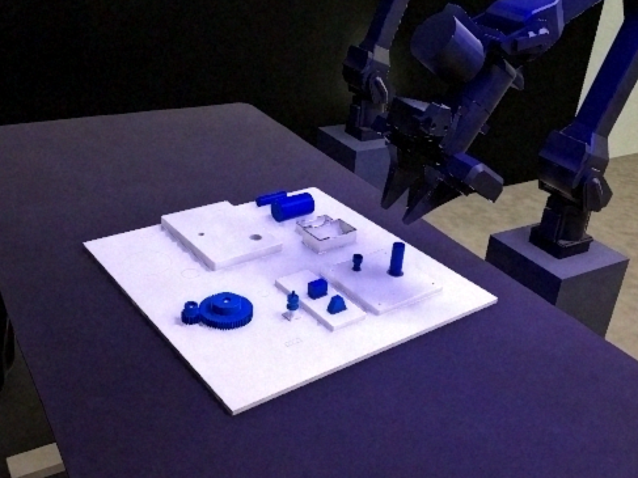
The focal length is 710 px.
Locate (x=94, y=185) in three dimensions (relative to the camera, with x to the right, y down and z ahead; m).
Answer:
(-0.352, -0.084, 1.112)

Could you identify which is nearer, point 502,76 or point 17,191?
point 502,76

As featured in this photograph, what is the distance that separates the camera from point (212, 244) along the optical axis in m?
0.930

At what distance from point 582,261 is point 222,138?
680 mm

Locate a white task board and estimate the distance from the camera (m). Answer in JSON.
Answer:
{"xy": [315, 339], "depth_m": 0.784}

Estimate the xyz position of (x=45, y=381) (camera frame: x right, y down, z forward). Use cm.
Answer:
(-27.1, 14.1, 70.0)

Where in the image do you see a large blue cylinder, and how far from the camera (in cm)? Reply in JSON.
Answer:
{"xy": [298, 210], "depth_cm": 102.7}

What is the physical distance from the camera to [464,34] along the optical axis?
74.5 cm

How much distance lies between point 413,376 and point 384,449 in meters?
0.115

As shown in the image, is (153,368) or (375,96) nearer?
(153,368)

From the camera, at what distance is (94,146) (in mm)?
1256

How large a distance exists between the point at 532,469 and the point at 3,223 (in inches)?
29.55

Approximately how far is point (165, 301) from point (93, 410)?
0.185 metres

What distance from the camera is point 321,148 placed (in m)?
1.435

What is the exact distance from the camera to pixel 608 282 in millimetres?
1024

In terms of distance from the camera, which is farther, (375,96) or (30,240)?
(375,96)

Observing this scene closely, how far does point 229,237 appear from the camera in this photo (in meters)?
0.950

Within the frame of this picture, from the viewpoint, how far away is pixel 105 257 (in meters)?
0.908

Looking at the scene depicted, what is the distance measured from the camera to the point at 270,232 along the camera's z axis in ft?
3.282
